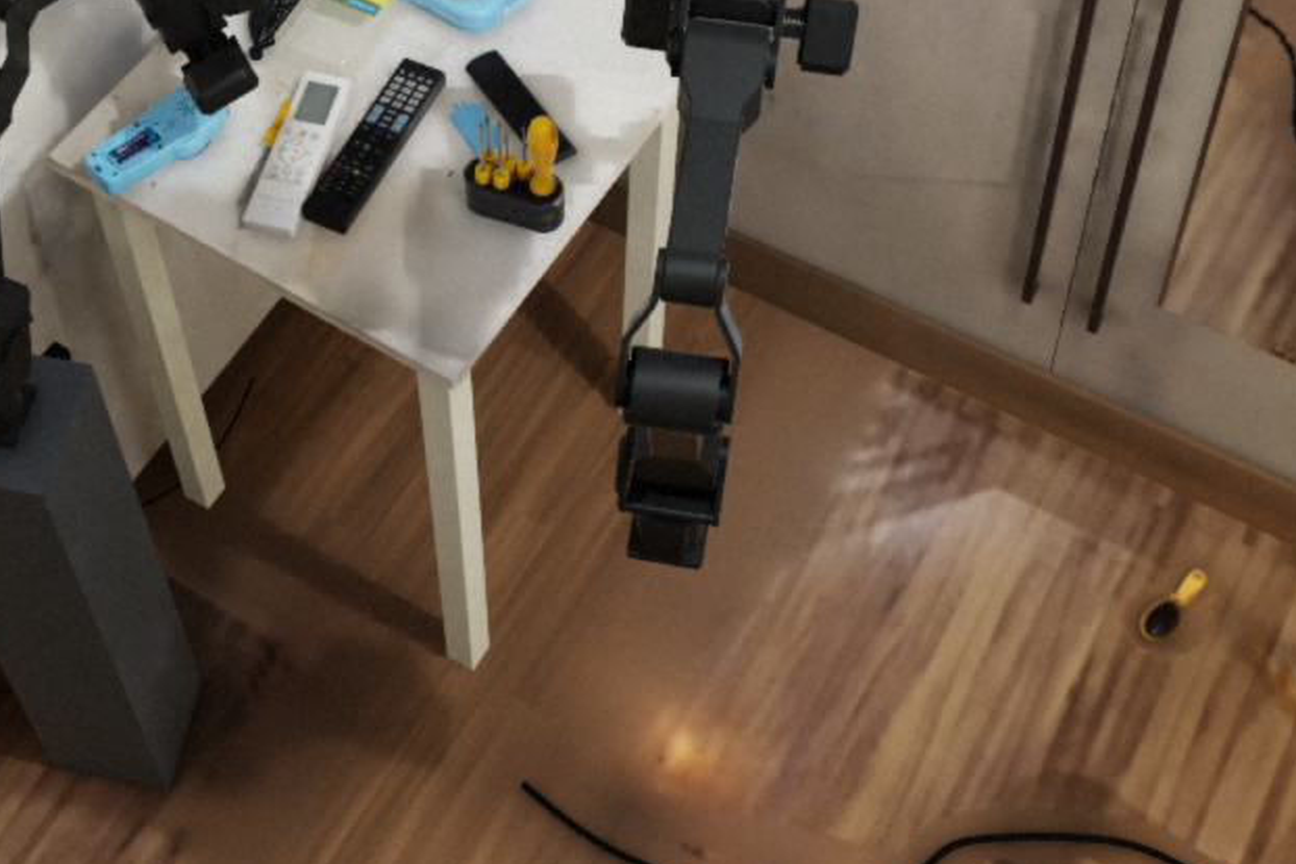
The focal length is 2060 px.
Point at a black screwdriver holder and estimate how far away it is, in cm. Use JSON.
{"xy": [517, 192], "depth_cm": 194.3}
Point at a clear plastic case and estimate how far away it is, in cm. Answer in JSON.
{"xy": [330, 5], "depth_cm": 210.4}
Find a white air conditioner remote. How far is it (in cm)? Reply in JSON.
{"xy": [276, 207], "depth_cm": 198.0}
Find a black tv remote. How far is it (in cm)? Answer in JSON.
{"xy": [367, 155], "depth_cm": 201.1}
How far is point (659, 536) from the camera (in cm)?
172.0
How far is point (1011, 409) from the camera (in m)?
2.627
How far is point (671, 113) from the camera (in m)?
2.167
